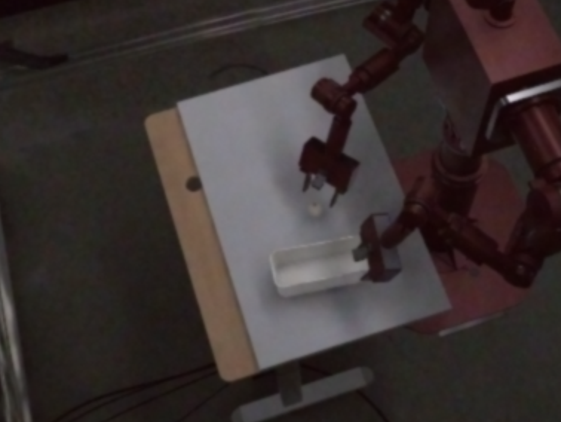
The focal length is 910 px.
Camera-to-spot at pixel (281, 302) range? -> 228 cm
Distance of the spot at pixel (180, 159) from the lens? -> 249 cm
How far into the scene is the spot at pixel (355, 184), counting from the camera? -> 241 cm
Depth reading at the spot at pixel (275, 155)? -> 246 cm
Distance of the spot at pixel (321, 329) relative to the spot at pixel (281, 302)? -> 12 cm
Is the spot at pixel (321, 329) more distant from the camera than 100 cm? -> Yes
